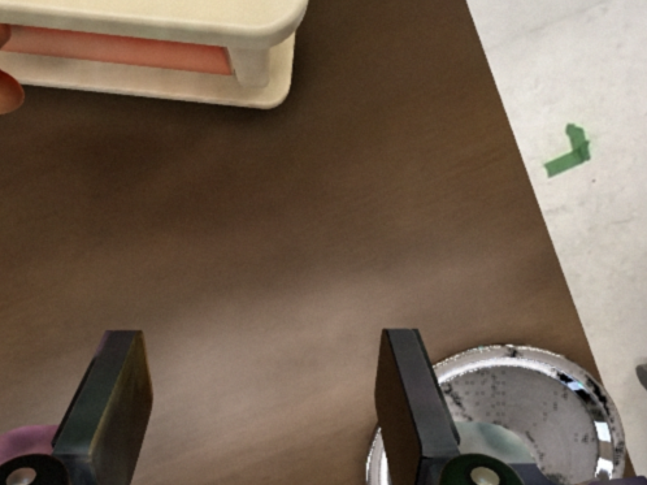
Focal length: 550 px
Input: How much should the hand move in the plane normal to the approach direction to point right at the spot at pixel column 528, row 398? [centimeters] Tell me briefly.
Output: Move 9.5 cm to the right and 5.8 cm down.
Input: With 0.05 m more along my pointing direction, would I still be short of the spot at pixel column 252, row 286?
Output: Yes.
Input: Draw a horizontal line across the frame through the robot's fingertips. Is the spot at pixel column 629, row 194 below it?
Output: No.
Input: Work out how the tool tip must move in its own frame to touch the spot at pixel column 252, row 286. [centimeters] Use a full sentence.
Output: It's 0.6 cm to the left, 1.8 cm down and 6.7 cm forward in the gripper's frame.
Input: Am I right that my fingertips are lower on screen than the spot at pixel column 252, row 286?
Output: Yes.
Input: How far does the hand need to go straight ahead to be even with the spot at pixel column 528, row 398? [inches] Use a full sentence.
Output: Moving straight along its axis, the tool tip reaches the level of the spot at pixel column 528, row 398 after 2.1 in.
